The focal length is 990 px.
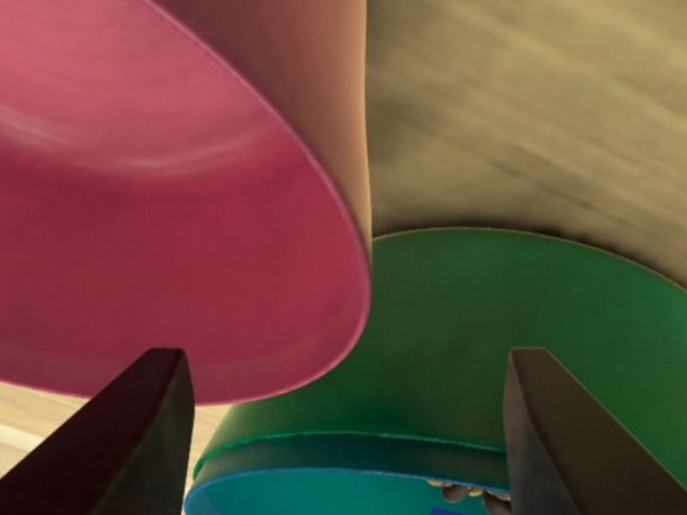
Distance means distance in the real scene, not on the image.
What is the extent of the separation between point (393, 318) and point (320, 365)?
0.035 m

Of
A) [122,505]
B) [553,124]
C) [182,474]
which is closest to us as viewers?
[122,505]

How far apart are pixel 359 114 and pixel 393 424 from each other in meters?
0.057

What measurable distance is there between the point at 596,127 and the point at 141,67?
74mm

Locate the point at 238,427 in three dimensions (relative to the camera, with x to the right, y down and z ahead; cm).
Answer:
(-1.9, 3.0, 17.6)

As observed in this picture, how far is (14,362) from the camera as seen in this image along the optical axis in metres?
0.176

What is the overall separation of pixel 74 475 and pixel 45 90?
0.106 meters

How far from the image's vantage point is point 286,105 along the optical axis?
0.093 meters

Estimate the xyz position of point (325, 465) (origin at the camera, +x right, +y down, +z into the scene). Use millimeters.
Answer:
(-3, 33, 155)

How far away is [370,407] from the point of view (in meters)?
0.159

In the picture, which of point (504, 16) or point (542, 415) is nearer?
point (542, 415)

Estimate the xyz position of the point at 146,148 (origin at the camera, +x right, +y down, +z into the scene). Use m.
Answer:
(-0.036, -0.020, 0.182)

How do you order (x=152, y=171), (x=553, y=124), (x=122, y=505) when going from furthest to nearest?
(x=152, y=171) > (x=553, y=124) > (x=122, y=505)

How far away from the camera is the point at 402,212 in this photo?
189 mm

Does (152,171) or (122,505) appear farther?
(152,171)

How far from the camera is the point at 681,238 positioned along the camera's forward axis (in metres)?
0.175

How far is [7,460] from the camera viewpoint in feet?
1.376

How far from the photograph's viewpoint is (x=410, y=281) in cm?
17.8

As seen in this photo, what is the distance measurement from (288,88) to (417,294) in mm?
86

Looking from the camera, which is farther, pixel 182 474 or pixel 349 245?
pixel 349 245

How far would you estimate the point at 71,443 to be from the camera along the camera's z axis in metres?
0.091

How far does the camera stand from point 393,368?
0.163 m

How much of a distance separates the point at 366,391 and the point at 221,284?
0.031m
